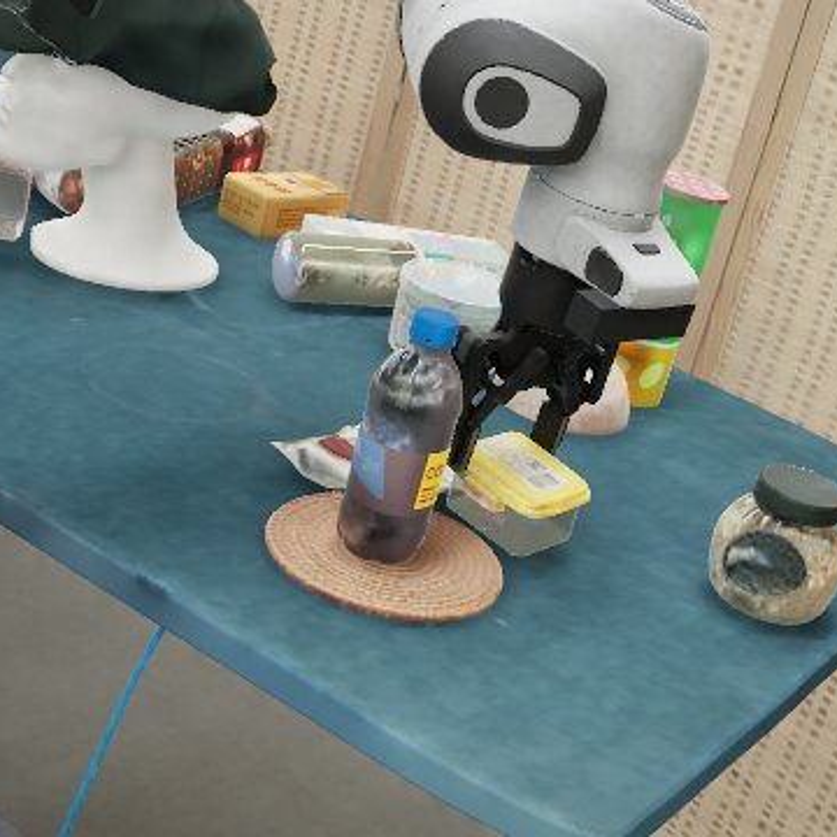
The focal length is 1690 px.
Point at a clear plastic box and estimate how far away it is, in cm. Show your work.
Location: (526, 542)
Endpoints: (446, 501), (569, 538)
Size in the image = sqrt((569 - 446)^2 + (538 - 501)^2) = 128 px
Real size: about 8.9 cm
Depth = focal length * real size / size in the image = 1690 * 8.9 / 128 = 117.5 cm
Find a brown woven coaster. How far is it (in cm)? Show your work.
Location: (424, 584)
Endpoints: (265, 536), (502, 582)
Size in the image = sqrt((502 - 265)^2 + (582 - 536)^2) = 241 px
Real size: about 15.5 cm
Depth = focal length * real size / size in the image = 1690 * 15.5 / 241 = 108.7 cm
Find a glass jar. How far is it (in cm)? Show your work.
Location: (763, 575)
Endpoints: (756, 618), (790, 520)
Size in the image = sqrt((790 - 756)^2 + (618 - 520)^2) = 104 px
Real size: about 7.3 cm
Depth = focal length * real size / size in the image = 1690 * 7.3 / 104 = 118.6 cm
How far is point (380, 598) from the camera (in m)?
1.038
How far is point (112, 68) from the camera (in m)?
1.256
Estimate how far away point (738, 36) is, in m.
1.774
